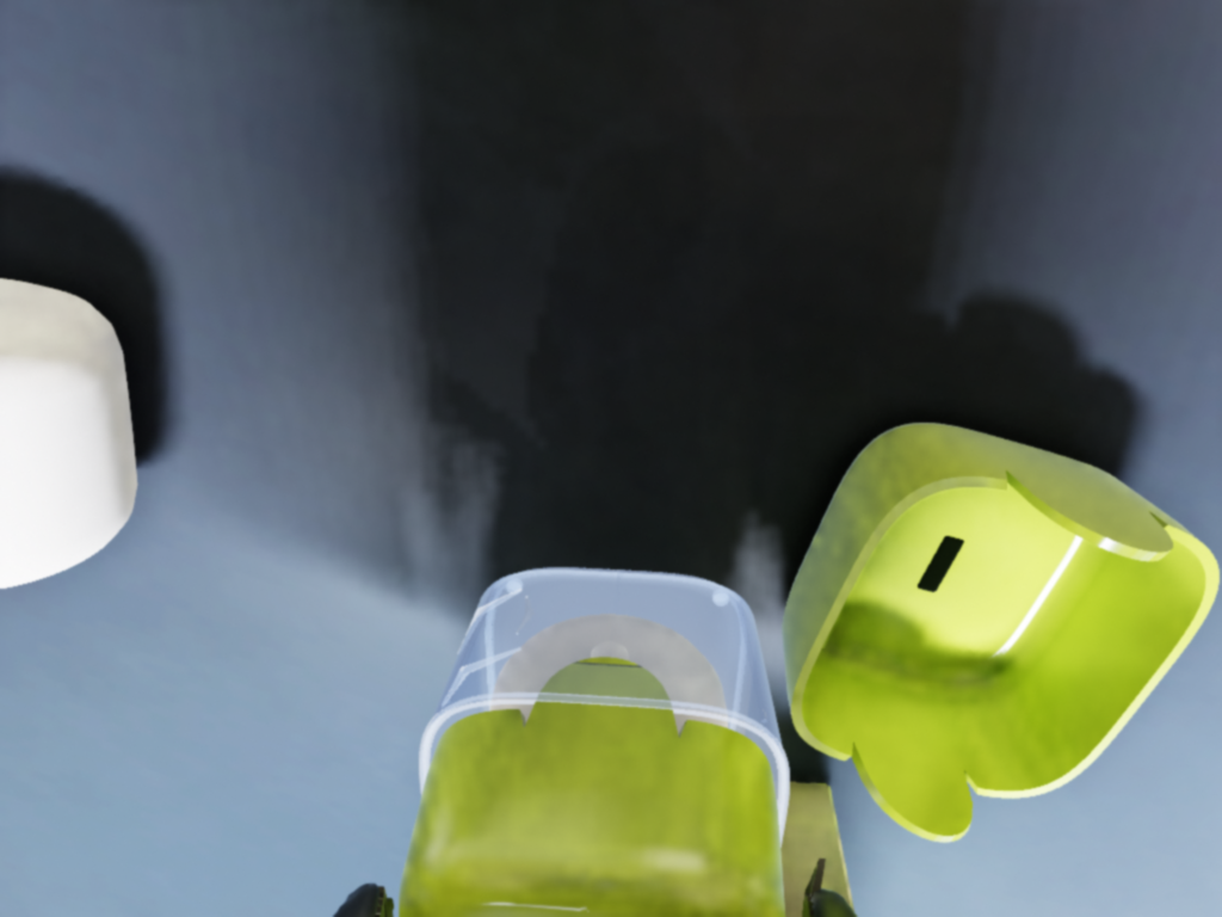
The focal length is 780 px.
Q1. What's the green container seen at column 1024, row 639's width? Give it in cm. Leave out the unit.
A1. 4.7

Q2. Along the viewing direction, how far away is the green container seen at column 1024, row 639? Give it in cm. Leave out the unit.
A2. 11.7

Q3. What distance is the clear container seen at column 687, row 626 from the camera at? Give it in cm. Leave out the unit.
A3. 10.4

